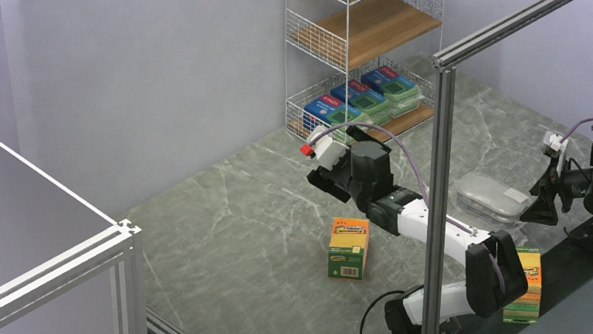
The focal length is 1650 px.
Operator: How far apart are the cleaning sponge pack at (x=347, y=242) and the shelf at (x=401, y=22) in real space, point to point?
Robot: roughly 0.61 meters
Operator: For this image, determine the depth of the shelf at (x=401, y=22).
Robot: roughly 3.67 meters
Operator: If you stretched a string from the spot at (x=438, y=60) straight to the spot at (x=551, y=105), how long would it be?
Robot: roughly 1.67 meters
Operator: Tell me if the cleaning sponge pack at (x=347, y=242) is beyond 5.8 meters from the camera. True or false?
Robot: false
